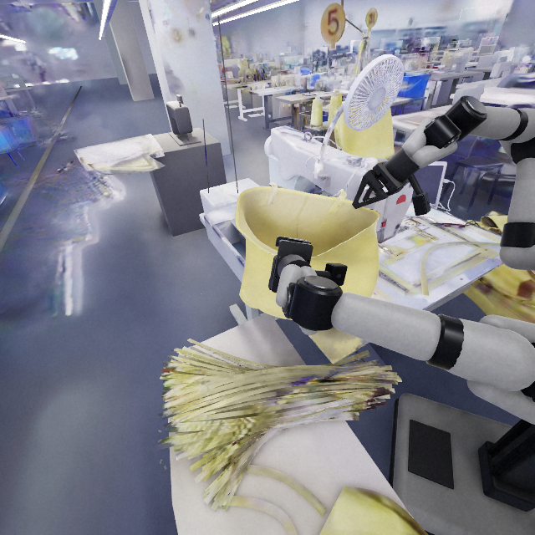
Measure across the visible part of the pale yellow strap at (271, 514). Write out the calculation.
Physical size ≈ 16.5 cm
Opposite edges: (233, 496), (294, 526)
Apparent size = √((294 - 233)² + (526 - 496)²) = 68 px
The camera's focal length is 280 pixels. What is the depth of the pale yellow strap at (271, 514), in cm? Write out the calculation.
Depth = focal length × physical size / apparent size = 280 × 16.5 / 68 = 67.9 cm
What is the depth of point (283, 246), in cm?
52.8
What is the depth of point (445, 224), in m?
1.076
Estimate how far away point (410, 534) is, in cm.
64.8
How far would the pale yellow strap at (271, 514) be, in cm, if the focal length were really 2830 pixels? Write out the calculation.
Depth = focal length × physical size / apparent size = 2830 × 16.5 / 68 = 686.7 cm
